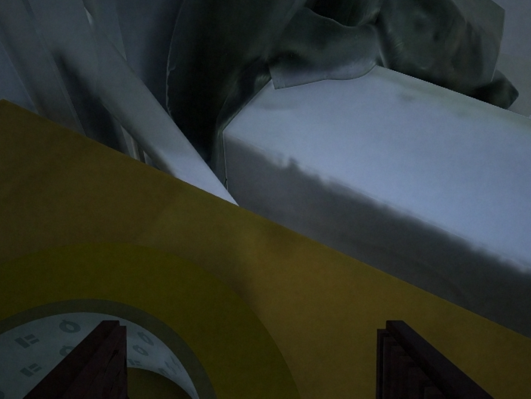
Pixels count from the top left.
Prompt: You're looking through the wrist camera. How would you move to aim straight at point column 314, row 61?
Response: right: 64 mm; up: 140 mm

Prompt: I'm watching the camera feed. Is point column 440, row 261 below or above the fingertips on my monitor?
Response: above

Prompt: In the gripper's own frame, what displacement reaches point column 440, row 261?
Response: right: 141 mm; down: 23 mm; forward: 184 mm

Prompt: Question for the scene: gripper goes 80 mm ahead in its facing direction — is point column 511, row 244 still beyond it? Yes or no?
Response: yes

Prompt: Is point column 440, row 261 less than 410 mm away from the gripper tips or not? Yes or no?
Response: yes

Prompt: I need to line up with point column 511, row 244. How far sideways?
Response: right: 173 mm

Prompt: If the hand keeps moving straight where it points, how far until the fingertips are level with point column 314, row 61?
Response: 261 mm

